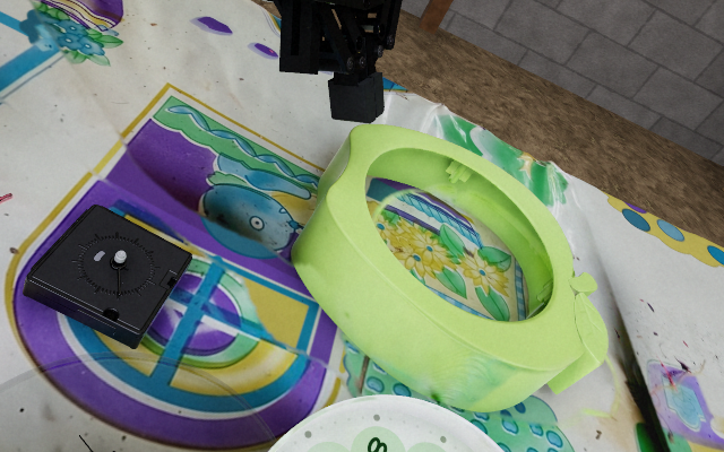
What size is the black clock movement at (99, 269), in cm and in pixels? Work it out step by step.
Real span: about 4.8 cm
Opposite edges: (53, 245), (165, 304)
Span in the image = sqrt((165 - 53)^2 + (304 - 245)^2) = 127 px
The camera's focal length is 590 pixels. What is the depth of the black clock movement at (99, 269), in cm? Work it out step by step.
Depth = focal length * real span / span in the image = 590 * 4.8 / 127 = 22.3 cm
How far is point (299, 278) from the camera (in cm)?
29.5
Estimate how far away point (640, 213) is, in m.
0.517
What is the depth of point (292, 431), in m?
0.199
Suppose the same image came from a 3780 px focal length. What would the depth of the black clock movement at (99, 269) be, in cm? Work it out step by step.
Depth = focal length * real span / span in the image = 3780 * 4.8 / 127 = 142.9 cm
